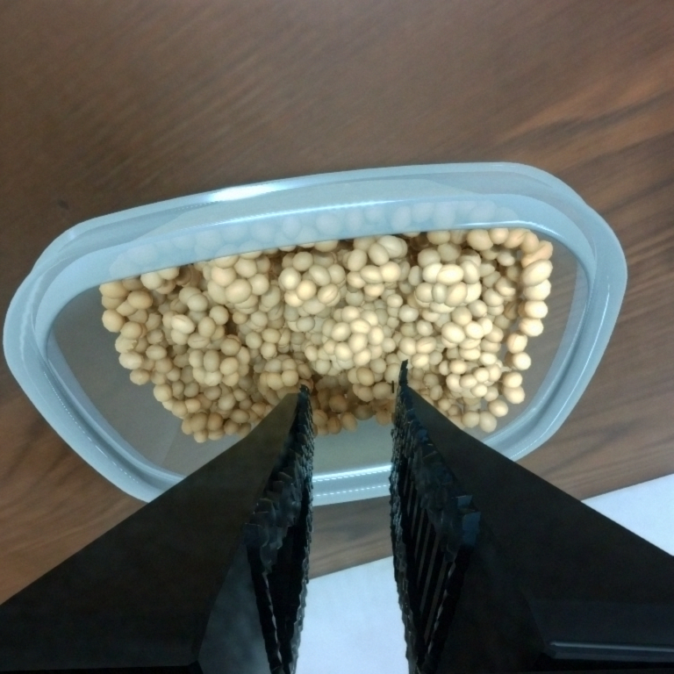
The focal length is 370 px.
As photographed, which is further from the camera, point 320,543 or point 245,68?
point 320,543

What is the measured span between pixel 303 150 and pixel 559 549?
13.7 centimetres

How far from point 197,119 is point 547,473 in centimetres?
34.3

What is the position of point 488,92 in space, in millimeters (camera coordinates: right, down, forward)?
(53, -85, 129)

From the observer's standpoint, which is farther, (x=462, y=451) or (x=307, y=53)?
(x=307, y=53)

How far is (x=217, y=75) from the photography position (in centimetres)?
11.9

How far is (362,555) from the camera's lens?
1.253 ft

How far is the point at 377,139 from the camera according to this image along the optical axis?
0.135m

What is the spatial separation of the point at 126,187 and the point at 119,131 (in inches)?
0.75

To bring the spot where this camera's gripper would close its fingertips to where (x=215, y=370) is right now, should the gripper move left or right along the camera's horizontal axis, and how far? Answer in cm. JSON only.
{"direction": "left", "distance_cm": 4.7}

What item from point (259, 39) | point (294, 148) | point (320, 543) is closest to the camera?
point (259, 39)

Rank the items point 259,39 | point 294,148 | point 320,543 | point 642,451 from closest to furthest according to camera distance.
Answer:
point 259,39, point 294,148, point 642,451, point 320,543

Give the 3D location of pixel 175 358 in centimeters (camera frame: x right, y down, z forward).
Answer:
(-6.2, 0.8, 14.1)

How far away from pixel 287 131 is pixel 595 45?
0.107 metres

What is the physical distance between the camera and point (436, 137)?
136 mm

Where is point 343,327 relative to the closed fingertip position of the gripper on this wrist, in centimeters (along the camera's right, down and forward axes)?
(-0.1, -2.3, 1.5)

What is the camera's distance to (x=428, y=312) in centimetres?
12.6

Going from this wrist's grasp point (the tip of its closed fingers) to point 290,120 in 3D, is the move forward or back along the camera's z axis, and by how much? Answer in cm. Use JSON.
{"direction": "forward", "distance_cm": 1.9}

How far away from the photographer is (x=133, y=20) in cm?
10.9

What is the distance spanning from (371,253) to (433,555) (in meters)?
0.077

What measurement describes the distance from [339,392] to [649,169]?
0.158 meters

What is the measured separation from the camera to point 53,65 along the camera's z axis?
11.3cm

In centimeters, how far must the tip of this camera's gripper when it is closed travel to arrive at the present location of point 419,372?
5.8

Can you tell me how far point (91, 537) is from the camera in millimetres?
306

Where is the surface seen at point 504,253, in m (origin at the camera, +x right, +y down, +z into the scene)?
(0.050, -0.025, 0.111)

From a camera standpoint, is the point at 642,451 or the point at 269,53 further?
the point at 642,451

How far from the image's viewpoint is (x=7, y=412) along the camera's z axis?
20.5 centimetres
